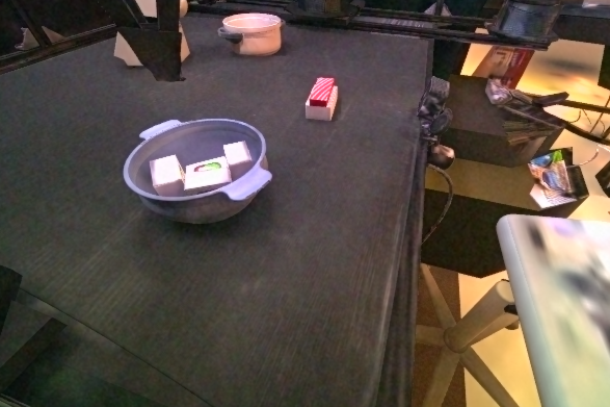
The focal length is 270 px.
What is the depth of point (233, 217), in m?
0.258
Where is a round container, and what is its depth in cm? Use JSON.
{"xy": [244, 31], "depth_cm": 51.8}
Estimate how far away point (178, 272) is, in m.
0.216
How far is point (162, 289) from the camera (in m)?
0.205
